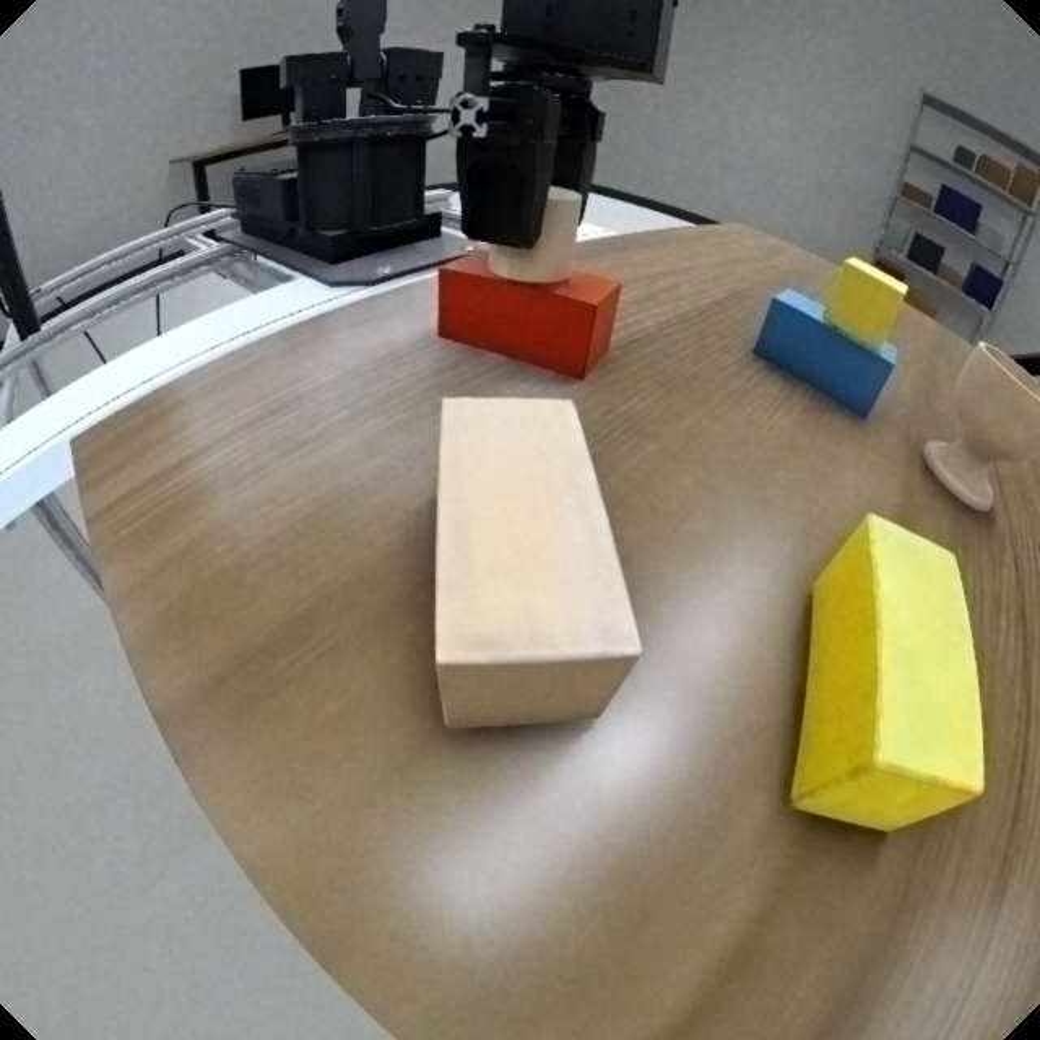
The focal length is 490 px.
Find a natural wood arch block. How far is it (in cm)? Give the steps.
Pixel: (527, 559)
Edge pixels: (435, 563), (620, 563)
Apparent size = 620 - 435 = 185 px
True size ≈ 2.9 cm
Distance from the camera = focal length × true size / apparent size = 490 × 2.9 / 185 = 7.7 cm
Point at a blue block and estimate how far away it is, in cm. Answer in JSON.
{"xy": [784, 327], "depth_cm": 18.2}
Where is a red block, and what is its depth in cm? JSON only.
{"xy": [579, 309], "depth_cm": 14.7}
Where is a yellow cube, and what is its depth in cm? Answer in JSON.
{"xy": [871, 306], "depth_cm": 15.0}
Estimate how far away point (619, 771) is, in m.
0.080
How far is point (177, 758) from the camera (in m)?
0.071
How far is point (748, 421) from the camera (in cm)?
16.0
